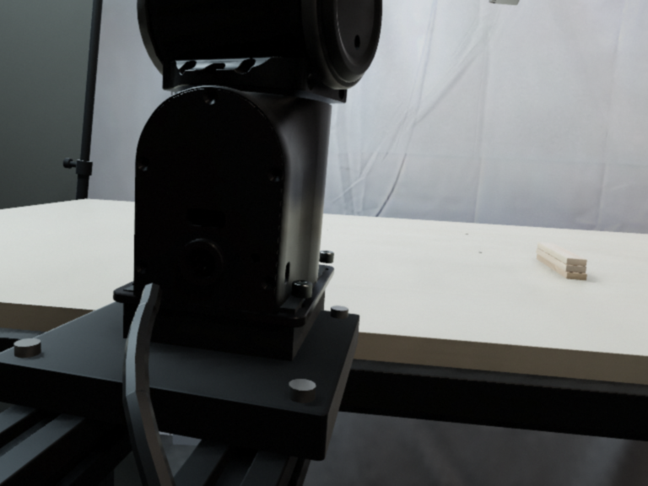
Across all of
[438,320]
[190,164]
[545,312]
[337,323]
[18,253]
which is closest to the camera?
[190,164]

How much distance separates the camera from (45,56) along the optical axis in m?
1.082

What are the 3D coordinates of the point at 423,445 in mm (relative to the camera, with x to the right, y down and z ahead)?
(232, 474, 1185)

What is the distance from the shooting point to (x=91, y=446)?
17.9 cm

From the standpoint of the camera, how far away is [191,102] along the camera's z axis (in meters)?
0.176

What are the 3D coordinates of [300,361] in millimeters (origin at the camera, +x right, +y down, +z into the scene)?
(-9, 46, 191)

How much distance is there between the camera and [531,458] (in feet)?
3.897

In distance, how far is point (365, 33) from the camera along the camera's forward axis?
0.700 ft

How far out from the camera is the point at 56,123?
110.4cm

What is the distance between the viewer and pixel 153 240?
187 millimetres

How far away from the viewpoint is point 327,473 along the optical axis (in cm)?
122.1

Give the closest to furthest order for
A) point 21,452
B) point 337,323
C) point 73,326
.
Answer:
point 21,452, point 73,326, point 337,323

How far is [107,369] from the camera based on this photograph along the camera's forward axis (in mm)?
169

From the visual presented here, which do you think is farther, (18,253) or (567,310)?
(18,253)

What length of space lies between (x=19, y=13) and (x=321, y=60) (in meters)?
1.200

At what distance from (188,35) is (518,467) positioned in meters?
1.265

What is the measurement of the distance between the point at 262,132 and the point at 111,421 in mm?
112

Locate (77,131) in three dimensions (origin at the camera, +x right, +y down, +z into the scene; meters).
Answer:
(-0.568, -0.257, 1.106)

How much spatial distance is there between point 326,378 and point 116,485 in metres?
1.318

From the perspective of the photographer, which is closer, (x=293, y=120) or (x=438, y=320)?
(x=293, y=120)

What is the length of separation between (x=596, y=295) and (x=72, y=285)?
1.315ft

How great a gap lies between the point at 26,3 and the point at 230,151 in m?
1.201
